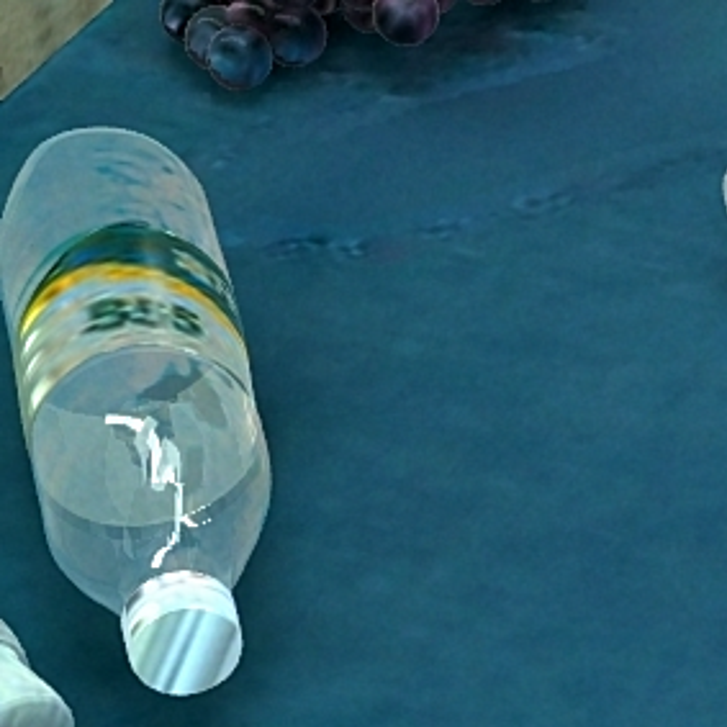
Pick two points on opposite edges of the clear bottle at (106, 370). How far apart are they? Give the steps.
Actual size ≈ 6.9 cm
Edge pixels: (18, 389), (246, 342)
Size in the image = √((246 - 18)² + (389 - 342)²) = 233 px
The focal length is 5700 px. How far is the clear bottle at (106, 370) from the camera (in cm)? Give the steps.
Depth = focal length × actual size / size in the image = 5700 × 6.9 / 233 = 168.8 cm
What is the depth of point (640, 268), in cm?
175.4
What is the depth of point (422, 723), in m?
1.60
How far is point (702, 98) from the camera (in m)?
1.82
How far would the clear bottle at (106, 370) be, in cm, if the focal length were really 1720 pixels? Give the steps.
Depth = focal length × actual size / size in the image = 1720 × 6.9 / 233 = 50.9 cm
